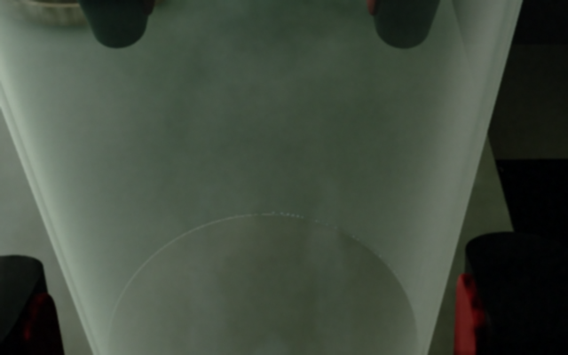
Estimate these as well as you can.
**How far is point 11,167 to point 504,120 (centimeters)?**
139.1 centimeters

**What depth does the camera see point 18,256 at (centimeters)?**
17.8 centimeters

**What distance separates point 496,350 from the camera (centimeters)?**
13.7 centimeters

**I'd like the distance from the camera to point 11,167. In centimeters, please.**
39.9 centimeters

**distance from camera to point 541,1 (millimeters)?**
1745 millimeters

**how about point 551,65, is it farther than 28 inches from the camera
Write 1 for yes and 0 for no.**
1

